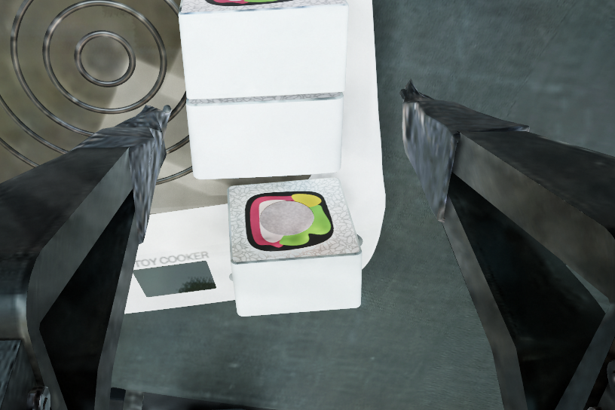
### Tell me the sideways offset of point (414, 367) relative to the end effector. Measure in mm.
Should be 74 millimeters right.

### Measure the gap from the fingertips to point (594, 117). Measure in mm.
Approximately 141 millimeters.

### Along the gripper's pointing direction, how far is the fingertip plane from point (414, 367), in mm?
Something like 43 millimeters.

